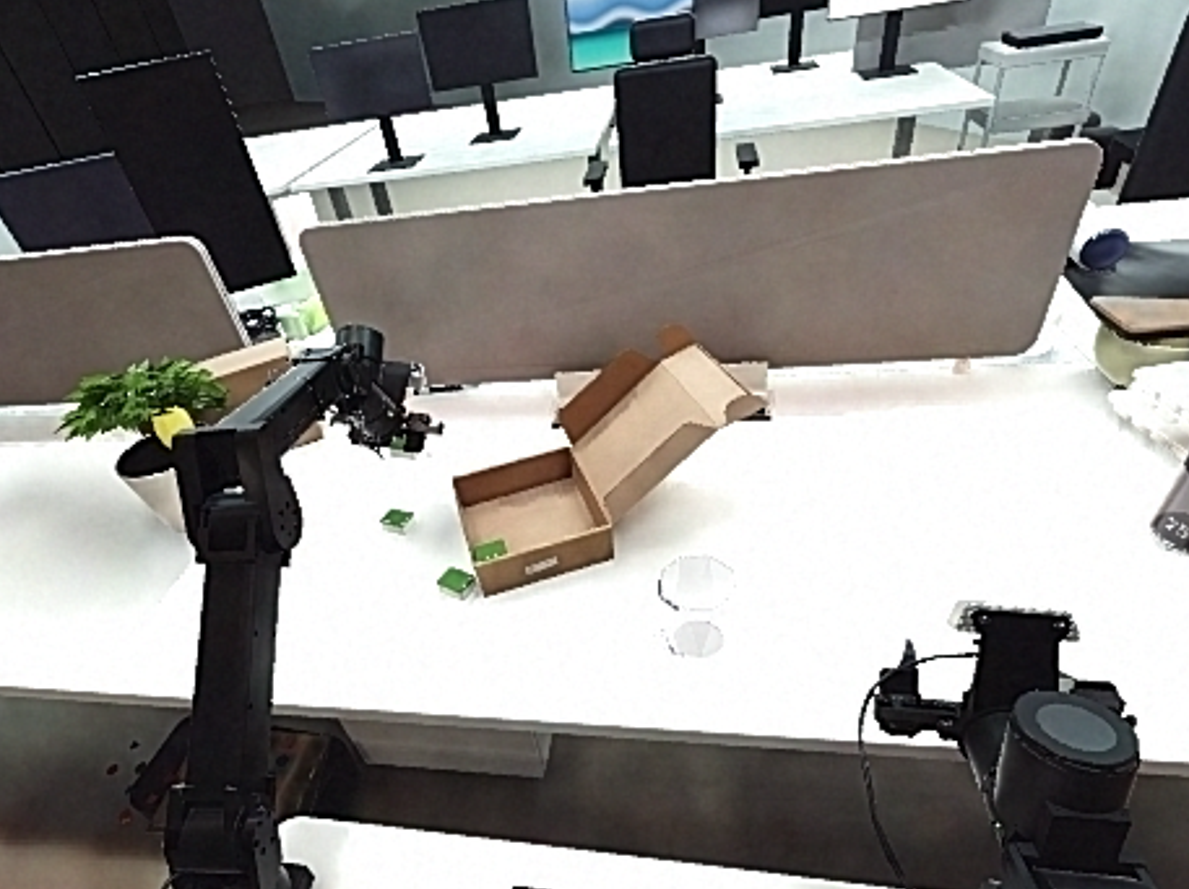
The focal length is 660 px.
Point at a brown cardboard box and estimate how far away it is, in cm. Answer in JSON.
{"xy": [659, 401], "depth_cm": 91.6}
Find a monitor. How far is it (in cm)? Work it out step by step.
Location: (157, 120)
Opposite edges: (140, 203), (247, 150)
Apparent size = sqrt((247 - 140)**2 + (203 - 150)**2) = 119 px
Actual size ~ 26.1 cm
Depth = focal length * actual size / apparent size = 660 * 26.1 / 119 = 144.8 cm
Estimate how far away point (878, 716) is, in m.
0.535
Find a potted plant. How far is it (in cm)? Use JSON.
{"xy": [102, 409], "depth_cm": 93.5}
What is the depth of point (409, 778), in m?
1.507
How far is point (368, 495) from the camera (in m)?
1.091
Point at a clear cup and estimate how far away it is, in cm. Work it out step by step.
Location: (708, 588)
Opposite edges: (686, 657), (703, 556)
Apparent size = sqrt((703 - 686)**2 + (657 - 556)**2) = 102 px
Actual size ~ 11.3 cm
Depth = focal length * actual size / apparent size = 660 * 11.3 / 102 = 73.1 cm
